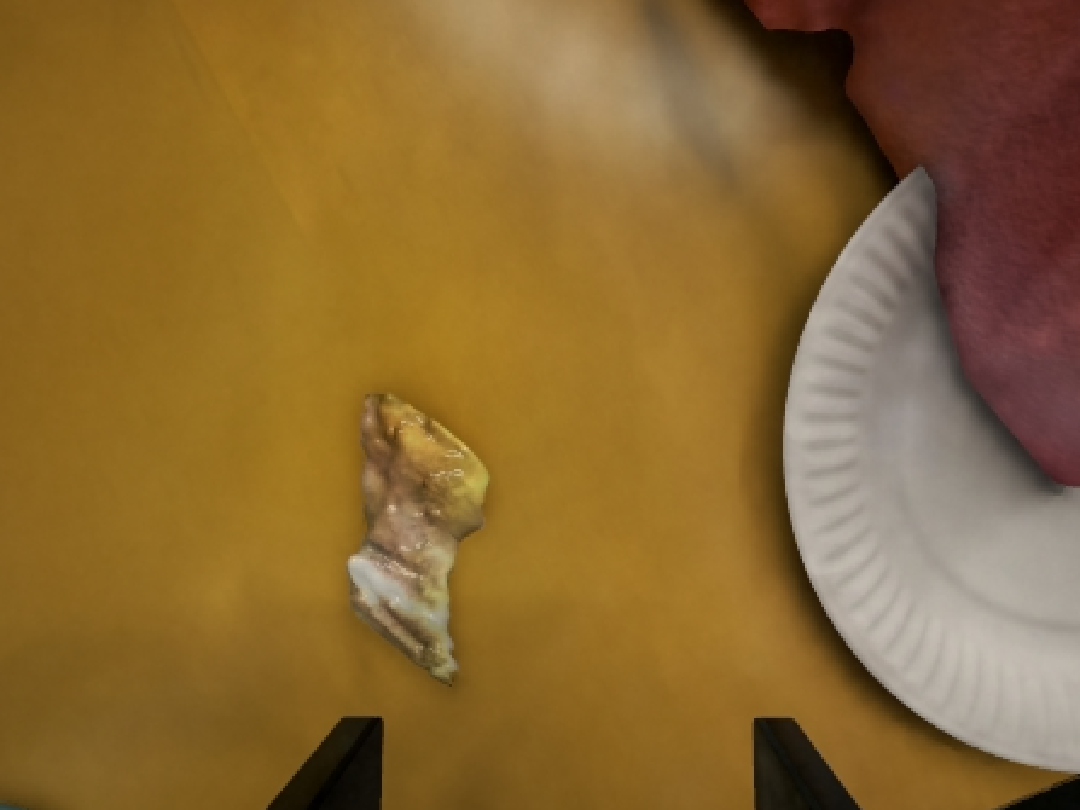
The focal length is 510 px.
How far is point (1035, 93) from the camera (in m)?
0.131
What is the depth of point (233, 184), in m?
0.176
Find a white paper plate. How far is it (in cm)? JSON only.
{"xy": [1030, 617], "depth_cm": 18.2}
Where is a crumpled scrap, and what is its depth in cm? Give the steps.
Location: (440, 479)
Edge pixels: (392, 645), (431, 418)
Apparent size = sqrt((431 - 392)^2 + (645 - 418)^2) = 230 px
Real size: about 8.1 cm
Depth = focal length * real size / apparent size = 510 * 8.1 / 230 = 18.0 cm
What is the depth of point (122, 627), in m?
0.188
